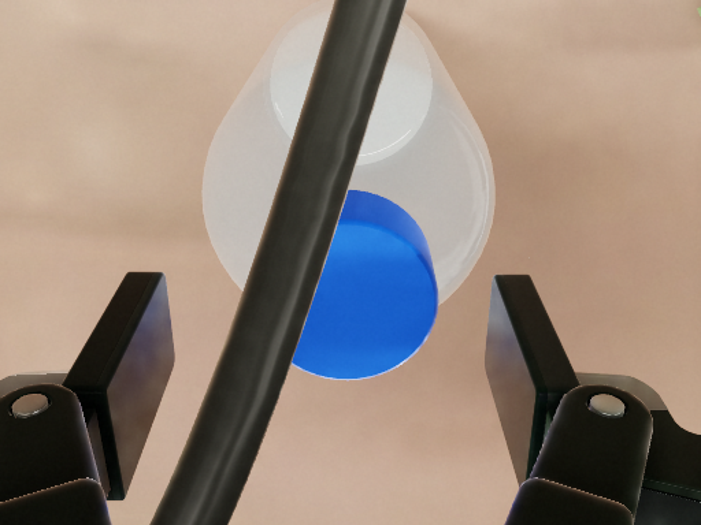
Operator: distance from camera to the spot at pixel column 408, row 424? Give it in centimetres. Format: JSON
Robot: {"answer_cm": 41.8}
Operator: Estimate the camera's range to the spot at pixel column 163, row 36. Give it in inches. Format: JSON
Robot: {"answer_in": 12.8}
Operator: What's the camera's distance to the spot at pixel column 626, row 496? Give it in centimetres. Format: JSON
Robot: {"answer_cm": 8.2}
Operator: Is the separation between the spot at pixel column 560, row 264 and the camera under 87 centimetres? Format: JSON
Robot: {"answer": true}
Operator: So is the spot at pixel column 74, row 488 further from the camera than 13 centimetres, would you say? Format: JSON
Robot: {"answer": false}
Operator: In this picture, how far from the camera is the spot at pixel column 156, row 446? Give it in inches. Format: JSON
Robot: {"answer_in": 16.7}
